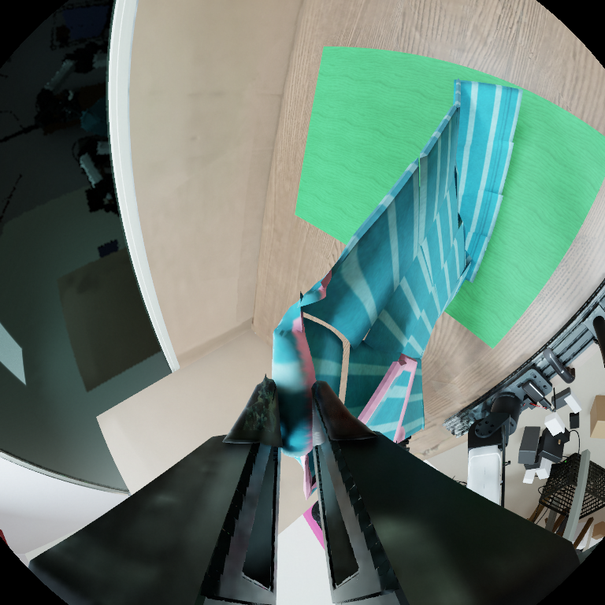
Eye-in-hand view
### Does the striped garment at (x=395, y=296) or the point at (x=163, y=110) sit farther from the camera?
The point at (x=163, y=110).

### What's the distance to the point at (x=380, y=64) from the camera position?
27.0 centimeters.

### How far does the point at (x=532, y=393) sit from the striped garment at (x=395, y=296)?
42.2 centimeters.

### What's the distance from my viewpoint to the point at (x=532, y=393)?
32.3 centimeters.

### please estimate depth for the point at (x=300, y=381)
6.9 centimeters.

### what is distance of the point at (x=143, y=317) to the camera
73.5 centimeters.

